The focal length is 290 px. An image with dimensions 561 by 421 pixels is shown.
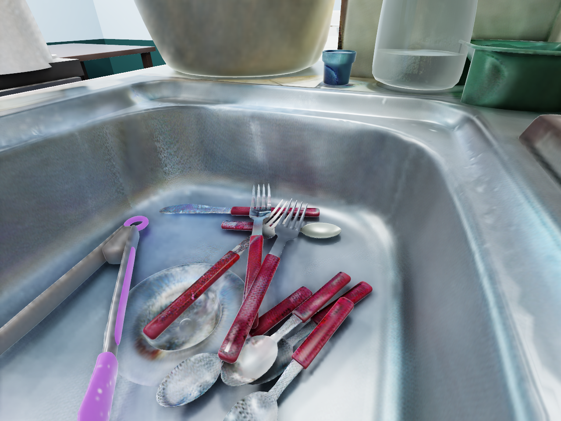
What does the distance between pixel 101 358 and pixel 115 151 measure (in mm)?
231

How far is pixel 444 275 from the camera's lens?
0.582 feet

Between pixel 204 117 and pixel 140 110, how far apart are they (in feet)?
0.24

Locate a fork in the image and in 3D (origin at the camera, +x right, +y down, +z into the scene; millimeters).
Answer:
[235, 345], at (-28, 86, 185)

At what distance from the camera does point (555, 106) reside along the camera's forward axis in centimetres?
26.5

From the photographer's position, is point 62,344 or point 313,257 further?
point 313,257

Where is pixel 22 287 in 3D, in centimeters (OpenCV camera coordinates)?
(-21.9, 6.5, 24.9)

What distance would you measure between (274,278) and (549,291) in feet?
0.64

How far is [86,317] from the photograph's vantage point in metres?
0.23

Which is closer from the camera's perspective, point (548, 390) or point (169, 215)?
point (548, 390)

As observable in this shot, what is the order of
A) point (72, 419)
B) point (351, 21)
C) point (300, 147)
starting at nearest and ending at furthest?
point (72, 419) < point (300, 147) < point (351, 21)

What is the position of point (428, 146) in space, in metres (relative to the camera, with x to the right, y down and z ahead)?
(0.129, -0.055, 0.254)

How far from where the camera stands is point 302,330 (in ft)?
0.70

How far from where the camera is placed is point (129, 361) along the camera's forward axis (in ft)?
0.67

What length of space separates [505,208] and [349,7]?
35.4 centimetres

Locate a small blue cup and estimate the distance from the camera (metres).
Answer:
(337, 70), 0.360 metres

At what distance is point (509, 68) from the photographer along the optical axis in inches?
10.05

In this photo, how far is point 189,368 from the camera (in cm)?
19.3

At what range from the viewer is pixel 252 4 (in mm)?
343

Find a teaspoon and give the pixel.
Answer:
[260, 349]
